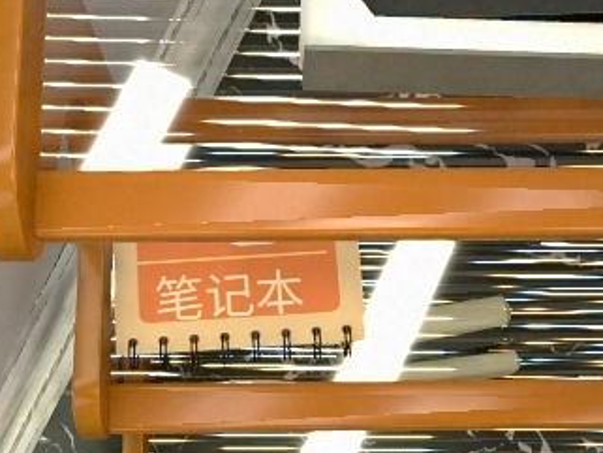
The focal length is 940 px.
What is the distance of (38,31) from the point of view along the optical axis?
279 millimetres

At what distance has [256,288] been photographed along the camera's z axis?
39.2 cm

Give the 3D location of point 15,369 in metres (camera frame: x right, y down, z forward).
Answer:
(-0.169, 0.085, 0.548)

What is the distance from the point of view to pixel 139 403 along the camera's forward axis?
380 mm

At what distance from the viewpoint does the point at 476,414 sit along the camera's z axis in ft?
1.259

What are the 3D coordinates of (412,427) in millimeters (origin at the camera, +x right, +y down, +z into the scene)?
(46, 83, 382)

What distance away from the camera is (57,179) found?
0.875 feet

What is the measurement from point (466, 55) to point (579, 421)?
0.627 ft

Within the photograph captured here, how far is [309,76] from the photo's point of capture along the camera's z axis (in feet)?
0.899

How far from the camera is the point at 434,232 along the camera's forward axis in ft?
0.875

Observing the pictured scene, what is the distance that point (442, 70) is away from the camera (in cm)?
26.9

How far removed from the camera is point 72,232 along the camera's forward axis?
0.262 metres

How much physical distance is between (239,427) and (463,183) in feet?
0.527

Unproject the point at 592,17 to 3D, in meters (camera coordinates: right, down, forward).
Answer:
(0.082, -0.058, 0.271)
